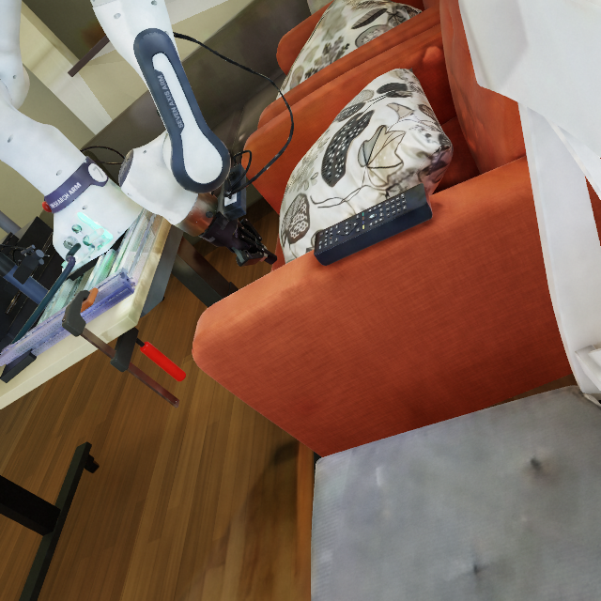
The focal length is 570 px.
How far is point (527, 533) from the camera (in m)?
0.55
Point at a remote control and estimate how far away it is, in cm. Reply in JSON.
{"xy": [374, 223], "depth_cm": 72.7}
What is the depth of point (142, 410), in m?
2.36
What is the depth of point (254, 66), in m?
2.75
